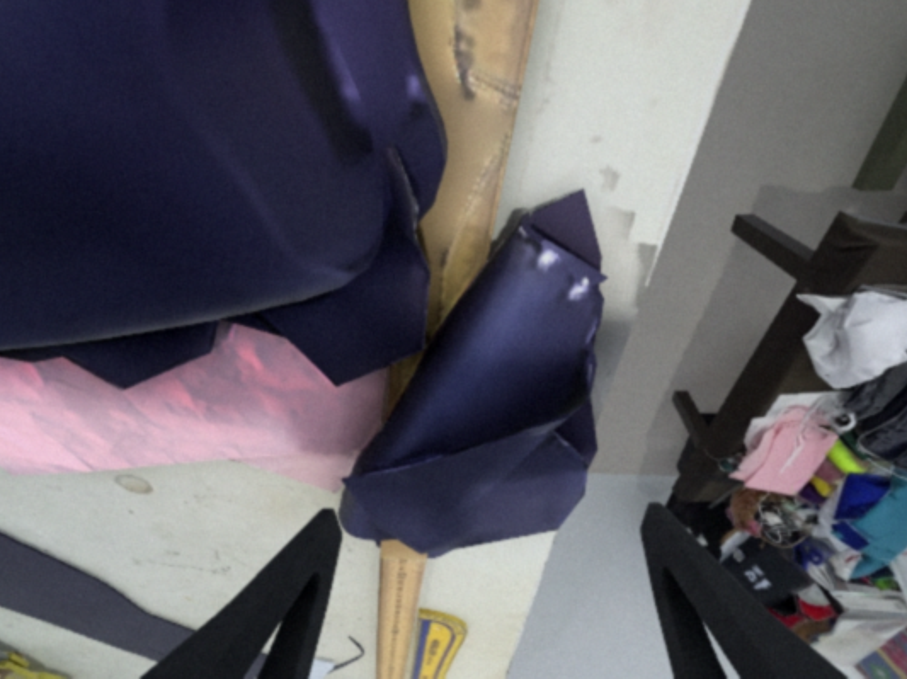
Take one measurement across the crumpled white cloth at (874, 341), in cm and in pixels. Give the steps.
Physical size: about 18.8 cm
Edges: (868, 285), (879, 374)
Size in pixels = sqrt((879 - 868)^2 + (374 - 285)^2) = 90 px
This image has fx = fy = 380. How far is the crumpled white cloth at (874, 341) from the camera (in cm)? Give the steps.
Distance from the camera = focal length * physical size / size in pixels = 380 * 18.8 / 90 = 79.4 cm
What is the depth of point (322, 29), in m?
0.07
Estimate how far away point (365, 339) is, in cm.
13.3
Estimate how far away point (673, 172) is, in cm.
10.8
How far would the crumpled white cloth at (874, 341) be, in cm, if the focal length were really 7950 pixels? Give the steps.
Distance from the camera = focal length * physical size / size in pixels = 7950 * 18.8 / 90 = 1660.7 cm
